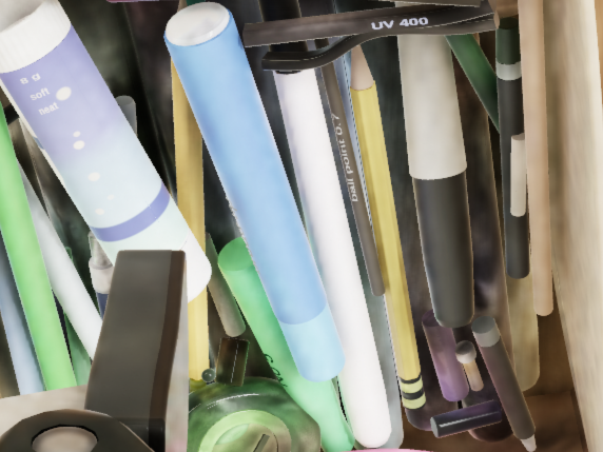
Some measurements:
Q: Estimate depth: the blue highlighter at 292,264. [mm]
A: 428 mm
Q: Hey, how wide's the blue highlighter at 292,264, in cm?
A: 1.7 cm
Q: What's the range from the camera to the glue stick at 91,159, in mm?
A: 400 mm
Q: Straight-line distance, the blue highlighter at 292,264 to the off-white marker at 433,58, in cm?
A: 6.7 cm
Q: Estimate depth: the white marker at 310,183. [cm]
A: 42.6 cm
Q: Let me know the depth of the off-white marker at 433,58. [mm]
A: 410 mm
